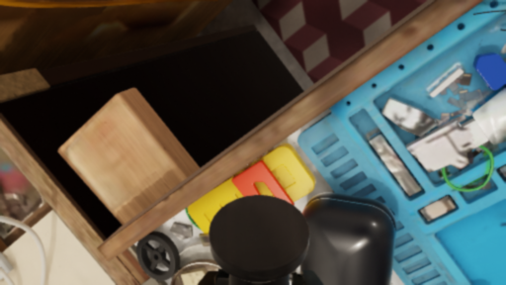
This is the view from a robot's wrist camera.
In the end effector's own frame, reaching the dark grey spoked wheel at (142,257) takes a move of 87 mm left, 132 mm down and 159 mm forward.
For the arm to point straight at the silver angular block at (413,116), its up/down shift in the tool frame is 12 mm down.
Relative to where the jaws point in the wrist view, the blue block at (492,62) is 18 mm up.
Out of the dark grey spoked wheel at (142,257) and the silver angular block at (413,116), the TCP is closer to the silver angular block.
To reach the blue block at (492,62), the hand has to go right.
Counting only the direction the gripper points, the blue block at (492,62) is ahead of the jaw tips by 130 mm.
